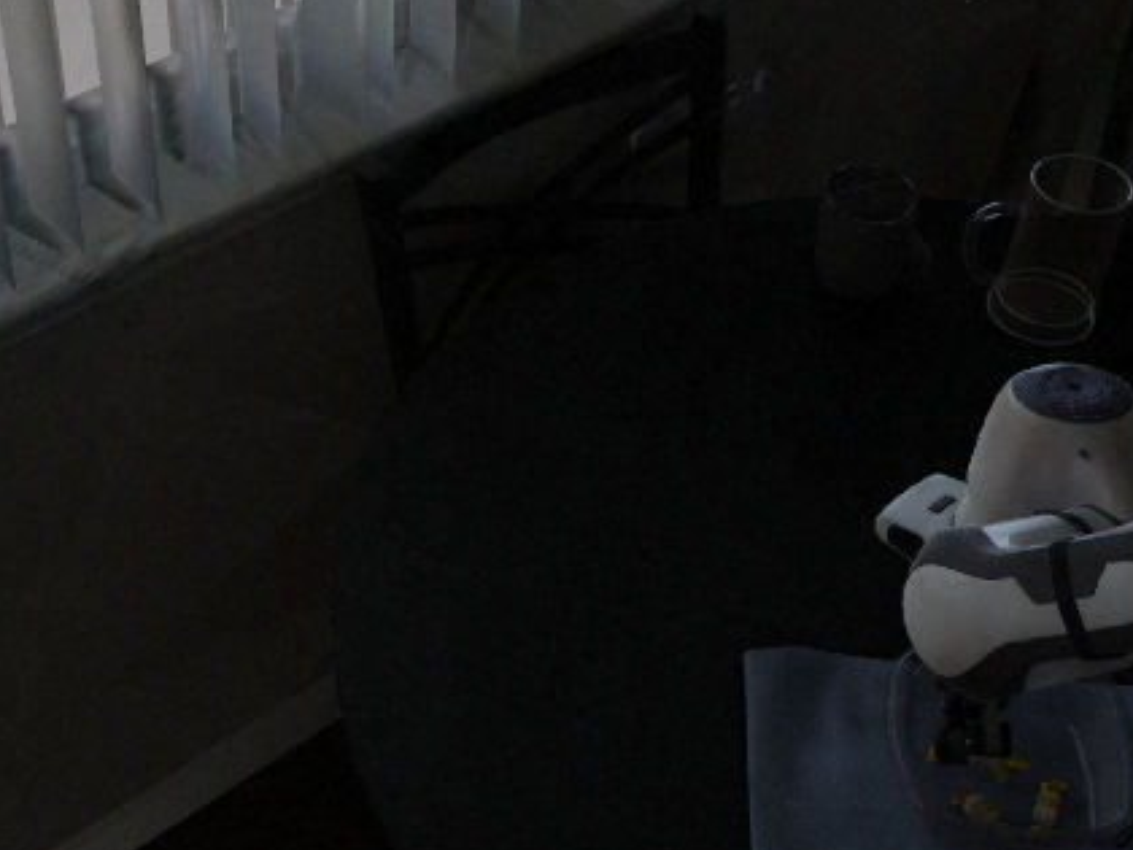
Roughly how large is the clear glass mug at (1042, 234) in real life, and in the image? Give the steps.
Actual size ~ 17.3 cm
Endpoints: (1012, 334), (1067, 154)
Apparent size = sqrt((1067 - 1012)**2 + (334 - 154)**2) = 188 px
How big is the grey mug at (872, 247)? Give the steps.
Actual size ~ 12.4 cm
Endpoints: (872, 165), (872, 296)
Apparent size = 296 - 165 = 131 px
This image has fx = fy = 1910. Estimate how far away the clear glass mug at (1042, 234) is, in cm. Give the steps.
Distance = focal length * actual size / apparent size = 1910 * 17.3 / 188 = 175.8 cm
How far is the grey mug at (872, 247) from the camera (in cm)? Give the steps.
Distance = focal length * actual size / apparent size = 1910 * 12.4 / 131 = 180.8 cm
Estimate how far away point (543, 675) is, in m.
1.49
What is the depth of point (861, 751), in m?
1.43
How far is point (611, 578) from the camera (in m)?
1.57
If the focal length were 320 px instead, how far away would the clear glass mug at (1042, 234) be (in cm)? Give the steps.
Distance = focal length * actual size / apparent size = 320 * 17.3 / 188 = 29.4 cm
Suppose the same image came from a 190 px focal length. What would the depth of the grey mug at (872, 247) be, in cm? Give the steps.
Distance = focal length * actual size / apparent size = 190 * 12.4 / 131 = 18.0 cm
